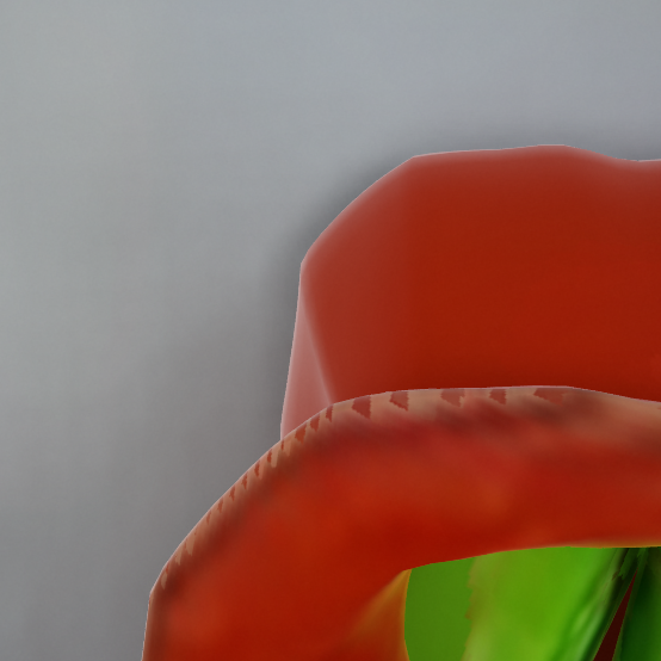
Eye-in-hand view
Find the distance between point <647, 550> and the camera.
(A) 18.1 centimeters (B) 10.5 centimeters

A

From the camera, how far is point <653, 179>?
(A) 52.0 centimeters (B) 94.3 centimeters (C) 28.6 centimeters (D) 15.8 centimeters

D

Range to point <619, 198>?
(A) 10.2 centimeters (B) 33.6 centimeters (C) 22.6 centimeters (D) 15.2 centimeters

D

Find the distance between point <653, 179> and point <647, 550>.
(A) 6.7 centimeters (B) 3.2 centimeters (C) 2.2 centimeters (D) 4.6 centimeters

A

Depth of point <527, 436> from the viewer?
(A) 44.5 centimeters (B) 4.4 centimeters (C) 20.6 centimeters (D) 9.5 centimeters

D

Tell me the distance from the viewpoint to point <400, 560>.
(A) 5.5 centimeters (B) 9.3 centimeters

B

